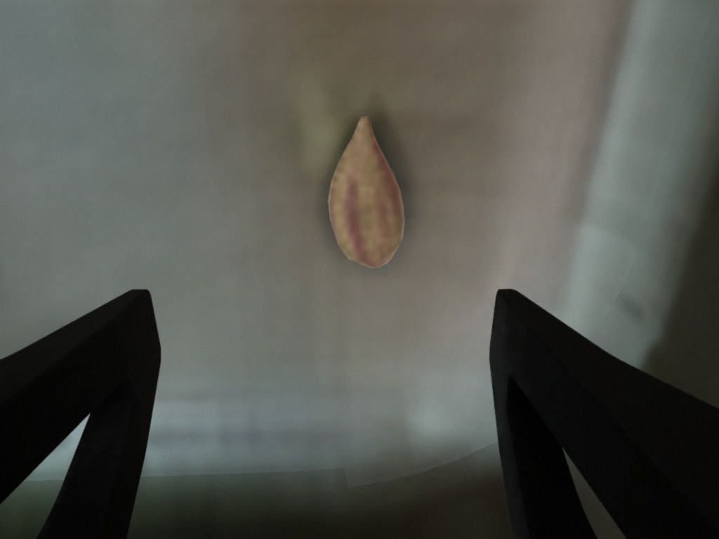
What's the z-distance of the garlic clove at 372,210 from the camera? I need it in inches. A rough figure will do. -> About 6in
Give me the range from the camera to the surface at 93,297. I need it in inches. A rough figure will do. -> About 7in
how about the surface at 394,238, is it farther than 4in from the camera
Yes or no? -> Yes
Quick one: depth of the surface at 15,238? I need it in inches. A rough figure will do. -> About 7in
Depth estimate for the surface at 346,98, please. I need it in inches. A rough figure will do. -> About 6in
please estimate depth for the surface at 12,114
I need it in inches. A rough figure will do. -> About 6in
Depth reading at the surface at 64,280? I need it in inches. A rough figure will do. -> About 7in
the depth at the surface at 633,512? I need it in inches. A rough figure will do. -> About 3in
